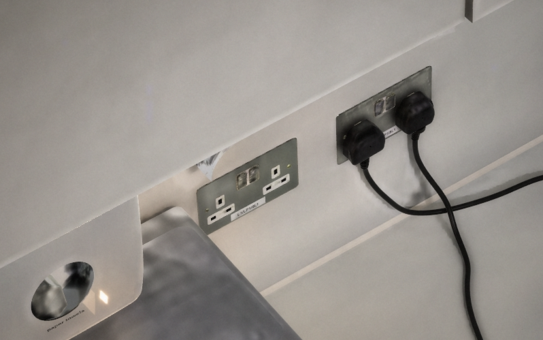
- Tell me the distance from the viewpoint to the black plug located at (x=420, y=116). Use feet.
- 10.9 feet
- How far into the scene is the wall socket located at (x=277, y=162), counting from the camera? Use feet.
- 10.6 feet
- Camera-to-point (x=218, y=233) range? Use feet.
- 10.7 feet
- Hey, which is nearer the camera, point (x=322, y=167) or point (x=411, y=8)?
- point (x=411, y=8)
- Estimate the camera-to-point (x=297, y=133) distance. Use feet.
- 10.6 feet
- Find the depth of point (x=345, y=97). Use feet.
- 10.7 feet
